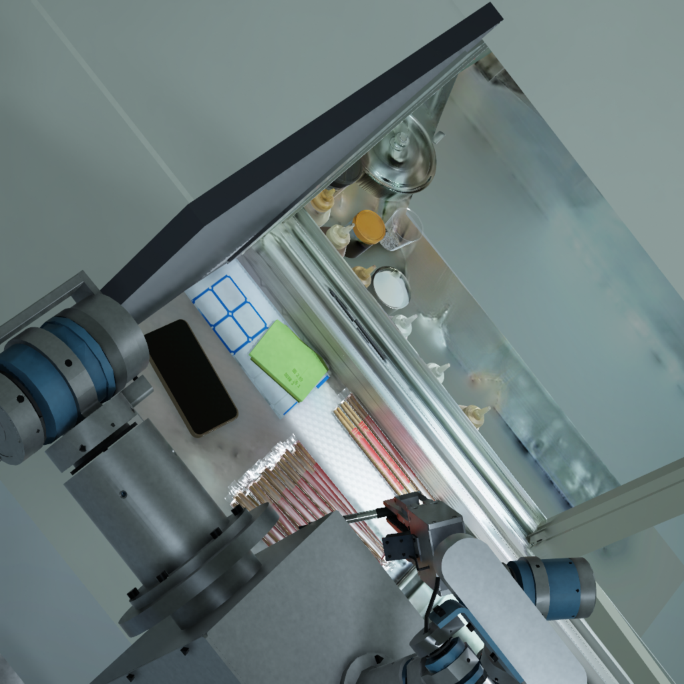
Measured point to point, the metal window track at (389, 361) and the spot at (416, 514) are 0.46 m apart.
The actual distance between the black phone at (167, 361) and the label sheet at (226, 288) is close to 0.16 m.
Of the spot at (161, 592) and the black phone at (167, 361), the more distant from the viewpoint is the black phone at (167, 361).
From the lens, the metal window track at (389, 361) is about 2.10 m away.
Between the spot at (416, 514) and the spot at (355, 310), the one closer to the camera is the spot at (416, 514).
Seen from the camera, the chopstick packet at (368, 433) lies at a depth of 2.11 m.
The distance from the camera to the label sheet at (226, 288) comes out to 2.08 m.
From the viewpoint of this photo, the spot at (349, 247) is 2.36 m away.
